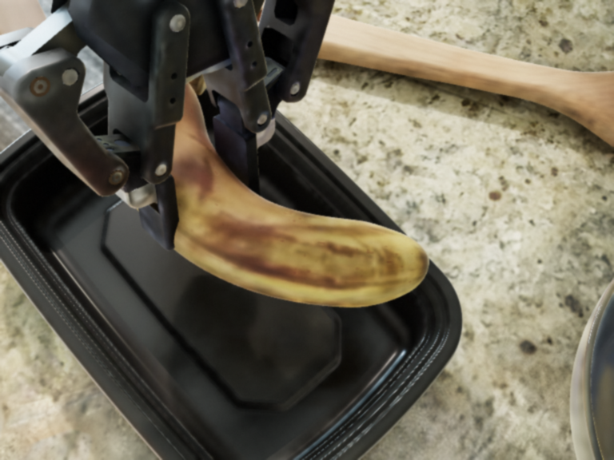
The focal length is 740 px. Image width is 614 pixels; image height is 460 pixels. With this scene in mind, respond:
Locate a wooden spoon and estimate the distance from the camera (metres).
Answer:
(514, 77), 0.429 metres

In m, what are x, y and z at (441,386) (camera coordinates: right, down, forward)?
(0.067, 0.078, 0.371)

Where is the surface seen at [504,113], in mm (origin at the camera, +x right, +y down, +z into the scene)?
(118, -69, 444)

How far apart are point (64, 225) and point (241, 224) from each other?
0.147 metres

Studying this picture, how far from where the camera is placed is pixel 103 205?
401 mm

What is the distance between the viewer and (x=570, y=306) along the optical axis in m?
0.393

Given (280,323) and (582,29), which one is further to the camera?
(582,29)

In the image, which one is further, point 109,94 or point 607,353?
point 607,353

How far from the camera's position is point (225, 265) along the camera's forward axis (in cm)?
29.2

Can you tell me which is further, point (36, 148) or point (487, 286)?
point (487, 286)

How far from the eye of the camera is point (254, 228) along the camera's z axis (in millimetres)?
289

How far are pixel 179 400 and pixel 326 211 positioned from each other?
11.8 centimetres

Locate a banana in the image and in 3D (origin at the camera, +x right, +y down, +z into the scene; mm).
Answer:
(241, 257), at (-25, 11, 289)

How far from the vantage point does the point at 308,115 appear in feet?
1.430

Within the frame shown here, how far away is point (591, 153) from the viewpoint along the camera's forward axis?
17.15 inches

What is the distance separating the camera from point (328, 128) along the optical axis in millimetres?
433

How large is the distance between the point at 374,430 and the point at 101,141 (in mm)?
163

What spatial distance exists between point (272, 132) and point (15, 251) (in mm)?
136

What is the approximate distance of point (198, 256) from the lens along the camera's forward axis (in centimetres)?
29.6
